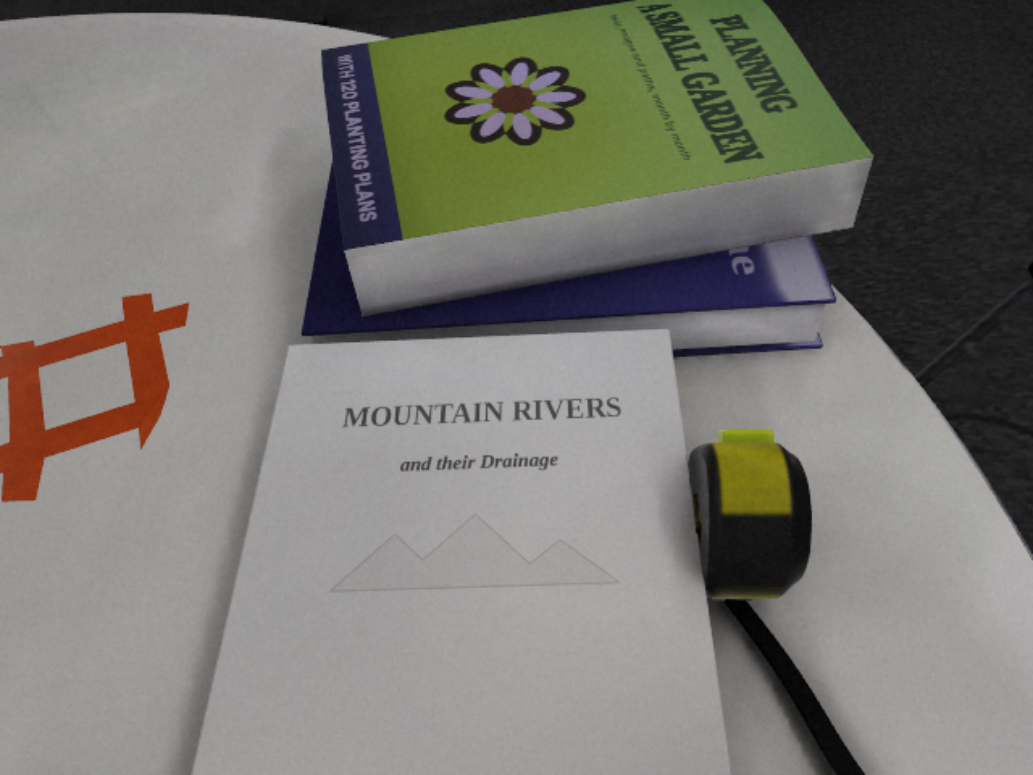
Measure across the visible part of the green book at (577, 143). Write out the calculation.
Real span ≈ 25.3 cm
Opposite edges: (335, 184), (834, 101)
Span in the image = √((834 − 335)² + (184 − 101)²) = 506 px
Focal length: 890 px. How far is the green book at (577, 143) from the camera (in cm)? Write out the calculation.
Depth = focal length × real span ÷ span in the image = 890 × 25.3 ÷ 506 = 44.5 cm
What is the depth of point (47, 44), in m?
0.703
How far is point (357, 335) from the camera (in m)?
0.440
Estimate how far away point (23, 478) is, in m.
0.432
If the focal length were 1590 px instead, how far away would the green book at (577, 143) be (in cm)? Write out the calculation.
Depth = focal length × real span ÷ span in the image = 1590 × 25.3 ÷ 506 = 79.5 cm
